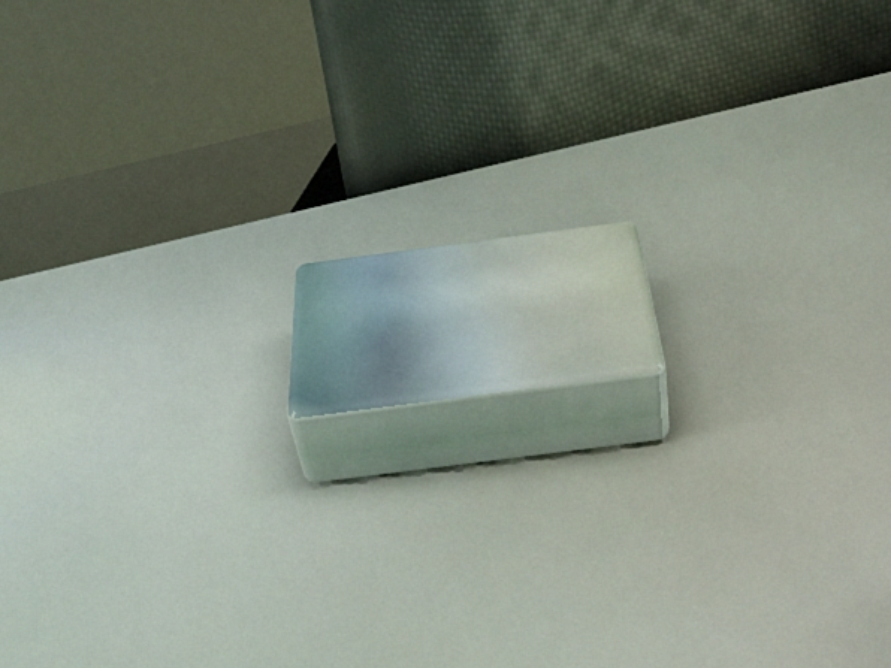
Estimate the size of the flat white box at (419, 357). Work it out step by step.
True size ≈ 12.2 cm
Edge pixels: (290, 374), (657, 328)
Apparent size = √((657 − 290)² + (374 − 328)²) = 370 px
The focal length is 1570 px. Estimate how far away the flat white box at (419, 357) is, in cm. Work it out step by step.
Distance = focal length × true size ÷ apparent size = 1570 × 12.2 ÷ 370 = 51.8 cm
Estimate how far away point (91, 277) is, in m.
0.632
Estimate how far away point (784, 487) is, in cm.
50.4
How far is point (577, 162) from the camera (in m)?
0.646
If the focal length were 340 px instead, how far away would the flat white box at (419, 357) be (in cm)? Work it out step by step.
Distance = focal length × true size ÷ apparent size = 340 × 12.2 ÷ 370 = 11.2 cm
